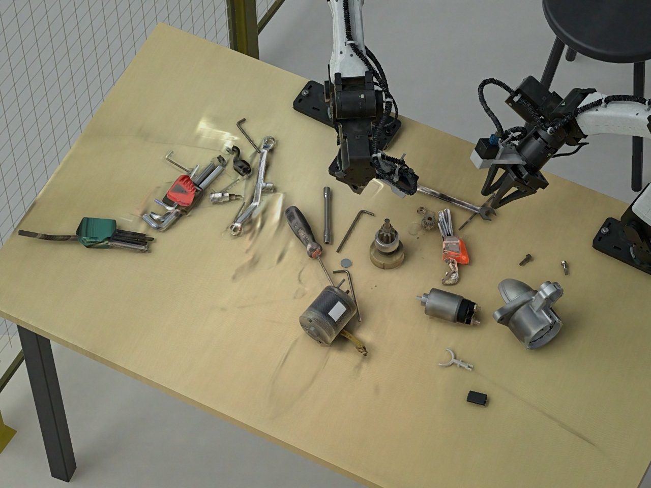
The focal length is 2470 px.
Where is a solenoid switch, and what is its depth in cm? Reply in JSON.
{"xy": [462, 312], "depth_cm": 429.2}
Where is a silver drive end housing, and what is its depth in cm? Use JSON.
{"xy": [530, 318], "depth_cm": 424.6}
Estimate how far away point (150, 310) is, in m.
4.352
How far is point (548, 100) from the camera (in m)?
4.251
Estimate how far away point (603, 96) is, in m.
4.166
